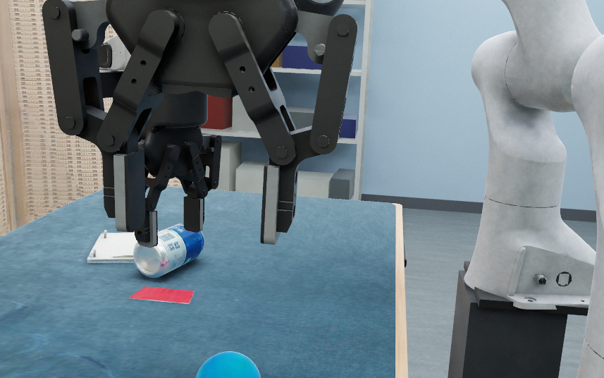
A string stretched from the point at (x=55, y=21) to the blue ball at (x=232, y=374) would measure 15.6 inches.
Of the point at (x=175, y=21) and the blue ball at (x=232, y=374), the camera is farther from the blue ball at (x=232, y=374).
In this image, the point at (x=199, y=324) is behind the point at (x=55, y=21) by roughly 21.3 inches.
The camera depth at the point at (x=492, y=82) is 36.8 inches.
From the viewpoint of this photo, the point at (x=252, y=19) is 10.5 inches away.
From the look of it, the point at (x=70, y=274) is 38.2 inches from the camera.
The point at (x=496, y=139) has a depth from the camera of 36.5 inches.
